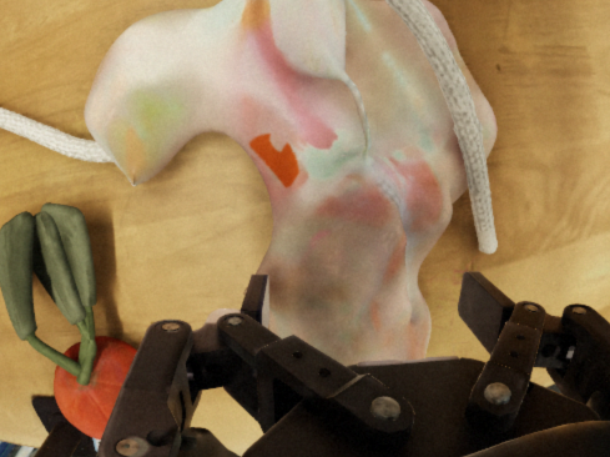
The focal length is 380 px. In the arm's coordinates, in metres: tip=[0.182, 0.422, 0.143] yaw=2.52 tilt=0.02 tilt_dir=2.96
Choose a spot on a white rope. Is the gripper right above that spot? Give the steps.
White rope: at (439, 58)
Where the gripper would land: (343, 238)
Gap right in the image ≈ 0.032 m
Gap up in the image ≈ 0.103 m
Image right, in the arm's axes = (cos(yaw), sin(yaw)) = (cos(2.52), sin(2.52)) = (-0.813, 0.582)
Image up, in the arm's axes = (-sin(yaw), cos(yaw)) = (-0.582, -0.813)
Move = gap right × image right + gap up × image up = 0.032 × (-0.813, 0.582) + 0.103 × (-0.582, -0.813) = (-0.086, -0.065) m
New position = tip + move = (0.182, 0.422) + (-0.086, -0.065) = (0.096, 0.357) m
Length of the move = √((-0.086)² + (-0.065)²) = 0.108 m
Lined up (within 0.02 m)? 0.108 ≥ 0.02, so no
